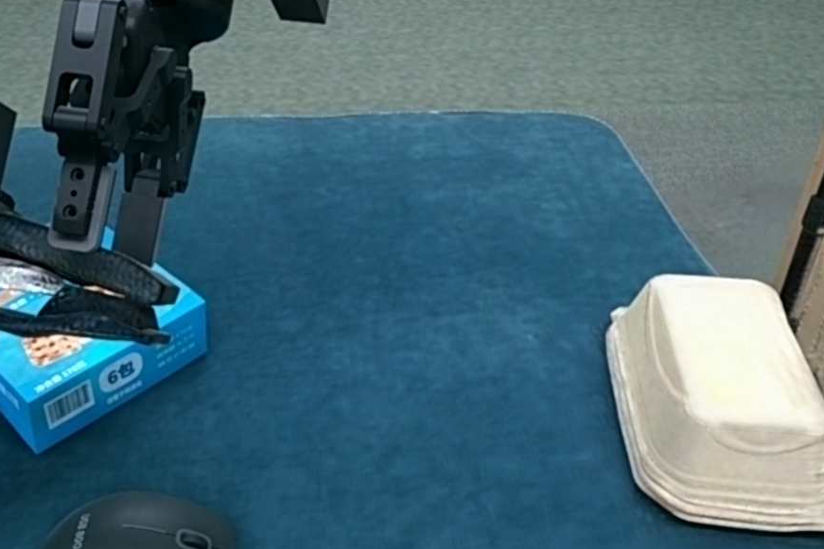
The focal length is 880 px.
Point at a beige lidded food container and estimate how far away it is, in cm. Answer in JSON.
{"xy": [734, 415], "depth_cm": 50.8}
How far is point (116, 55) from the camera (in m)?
0.370
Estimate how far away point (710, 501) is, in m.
0.514
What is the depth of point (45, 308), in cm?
39.4
